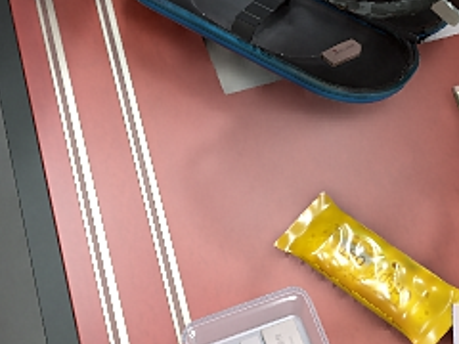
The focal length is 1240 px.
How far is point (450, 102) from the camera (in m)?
0.889
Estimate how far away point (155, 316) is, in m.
0.848
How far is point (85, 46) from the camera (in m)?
0.943
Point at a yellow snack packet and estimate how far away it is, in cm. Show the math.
Position in the image: (331, 230)
Opposite edges: (355, 297), (393, 246)
Span in pixels = sqrt((393 - 355)^2 + (297 - 246)^2) = 64 px
True span: about 4.4 cm
Distance = focal length * true span / span in pixels = 1240 * 4.4 / 64 = 85.2 cm
